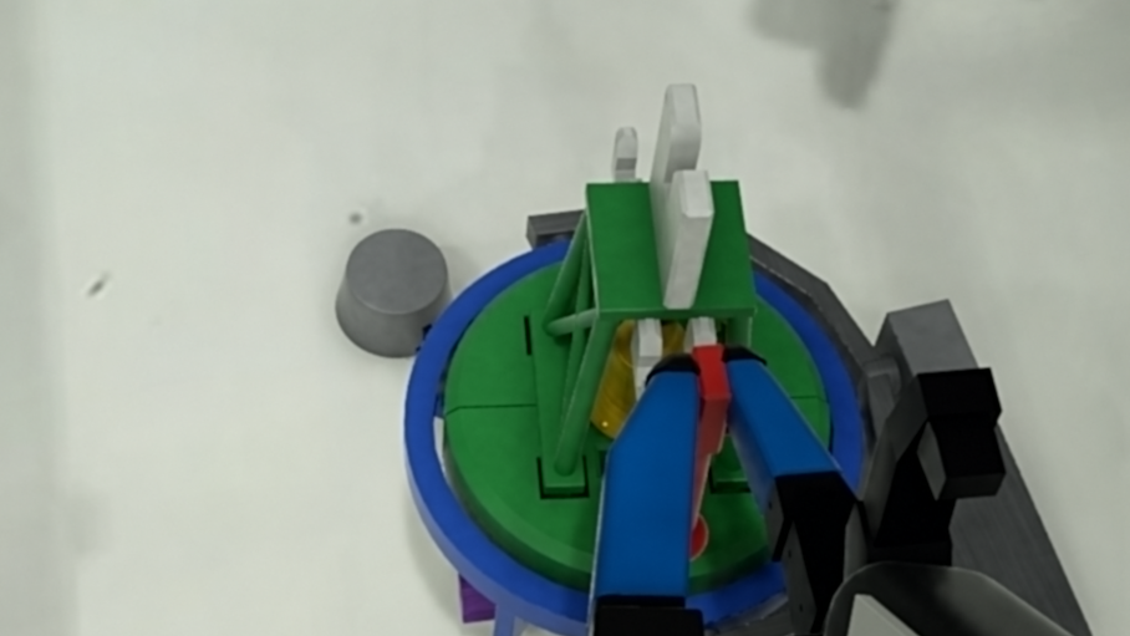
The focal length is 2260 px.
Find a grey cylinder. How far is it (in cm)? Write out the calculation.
Pixel: (397, 284)
Edge pixels: (356, 345), (428, 238)
Apparent span = √((428 − 356)² + (345 − 238)²) = 129 px
Real span ≈ 3.8 cm
Depth = focal length × real span ÷ apparent span = 2260 × 3.8 ÷ 129 = 66.6 cm
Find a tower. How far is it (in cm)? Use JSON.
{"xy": [691, 250], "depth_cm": 43.4}
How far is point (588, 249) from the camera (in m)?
0.47
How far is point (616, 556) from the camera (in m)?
0.39
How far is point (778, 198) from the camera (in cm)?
69.4
